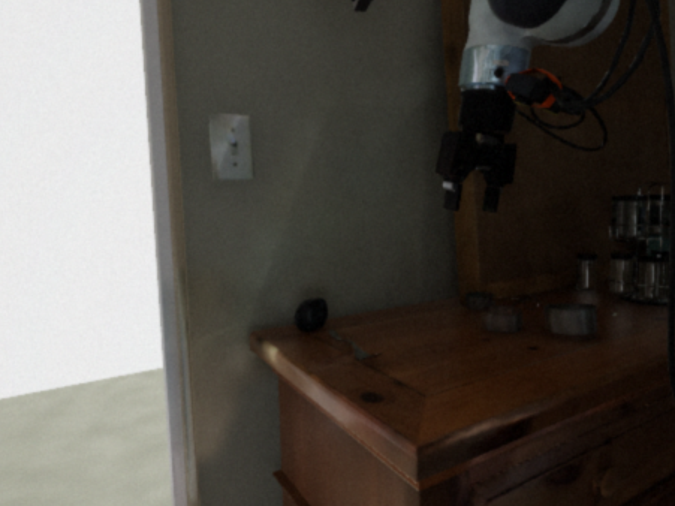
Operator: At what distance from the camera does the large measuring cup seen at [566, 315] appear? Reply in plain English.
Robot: 75.8cm, roughly.
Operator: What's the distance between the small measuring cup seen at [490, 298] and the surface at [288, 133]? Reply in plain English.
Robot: It comes to 53.4cm.
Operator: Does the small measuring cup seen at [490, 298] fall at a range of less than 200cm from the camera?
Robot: yep
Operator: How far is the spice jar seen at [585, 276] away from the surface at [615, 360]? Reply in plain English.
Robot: Roughly 52.0cm in a straight line.
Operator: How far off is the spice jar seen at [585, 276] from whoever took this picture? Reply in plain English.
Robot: About 113.1cm.
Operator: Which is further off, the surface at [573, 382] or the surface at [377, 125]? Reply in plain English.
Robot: That's the surface at [377, 125].
